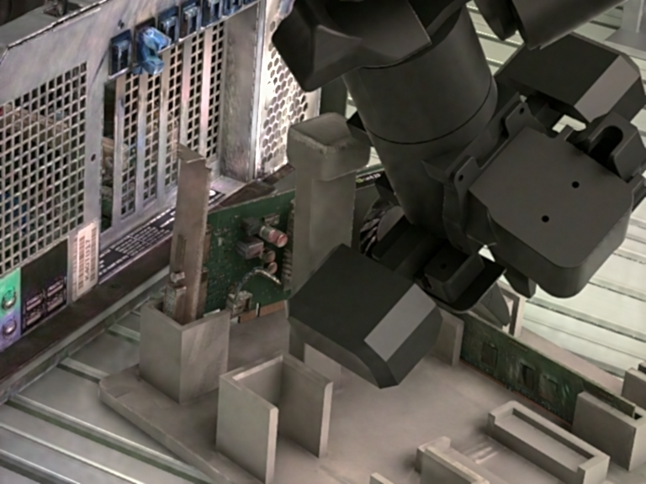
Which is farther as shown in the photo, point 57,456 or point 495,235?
point 57,456

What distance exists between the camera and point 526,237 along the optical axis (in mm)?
758

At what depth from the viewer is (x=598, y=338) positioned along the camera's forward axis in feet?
3.203

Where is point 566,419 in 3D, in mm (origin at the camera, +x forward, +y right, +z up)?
(887, 115, -84)

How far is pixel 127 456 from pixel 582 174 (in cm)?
24.5

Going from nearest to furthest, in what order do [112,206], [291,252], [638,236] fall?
[291,252], [112,206], [638,236]

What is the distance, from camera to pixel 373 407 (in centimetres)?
88.8

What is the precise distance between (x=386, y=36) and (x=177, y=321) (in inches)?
8.28

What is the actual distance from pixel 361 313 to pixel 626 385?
0.559 ft

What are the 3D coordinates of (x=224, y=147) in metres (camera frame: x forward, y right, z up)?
(1.054, -0.055, 0.053)

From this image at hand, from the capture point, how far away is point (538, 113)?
833 mm

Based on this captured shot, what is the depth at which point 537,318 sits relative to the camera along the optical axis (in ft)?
3.244

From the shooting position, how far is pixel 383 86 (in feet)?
2.409

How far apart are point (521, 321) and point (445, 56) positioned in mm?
256

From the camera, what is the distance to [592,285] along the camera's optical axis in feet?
3.363

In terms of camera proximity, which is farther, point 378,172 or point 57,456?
point 378,172

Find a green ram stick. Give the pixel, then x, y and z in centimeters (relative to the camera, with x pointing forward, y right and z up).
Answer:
(555,396), at (88.6, 11.0, -7.3)

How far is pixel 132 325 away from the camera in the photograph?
950 mm
